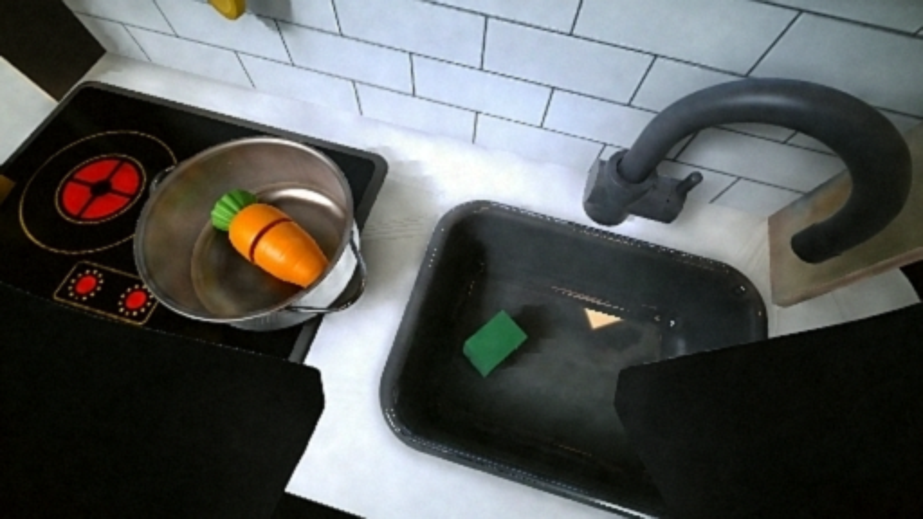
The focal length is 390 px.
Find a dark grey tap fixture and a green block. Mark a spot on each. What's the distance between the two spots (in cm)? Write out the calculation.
Dark grey tap fixture: at (673, 208), depth ≈ 26.7 cm
Green block: at (491, 346), depth ≈ 28.1 cm
Offset in the image plane ≈ 15.7 cm
Depth offset = 28.1 − 26.7 = 1.4 cm
Straight-line distance = √(offset in the image plane² + depth offset²) = √(15.7² + 1.4²) = 15.8 cm
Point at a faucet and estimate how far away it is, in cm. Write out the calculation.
Position in the image: (612, 190)
Edge pixels: (589, 172), (657, 216)
Apparent size = √((657 − 589)² + (216 − 172)²) = 81 px
True size ≈ 5.6 cm
Depth = focal length × true size / apparent size = 390 × 5.6 / 81 = 27.0 cm
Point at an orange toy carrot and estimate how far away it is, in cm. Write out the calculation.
Position in the image: (253, 231)
Edge pixels: (249, 261), (287, 216)
Apparent size = √((287 − 249)² + (261 − 216)²) = 59 px
True size ≈ 3.6 cm
Depth = focal length × true size / apparent size = 390 × 3.6 / 59 = 23.8 cm
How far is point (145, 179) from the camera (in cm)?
29.7
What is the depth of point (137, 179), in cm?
29.6
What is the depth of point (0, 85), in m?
0.332
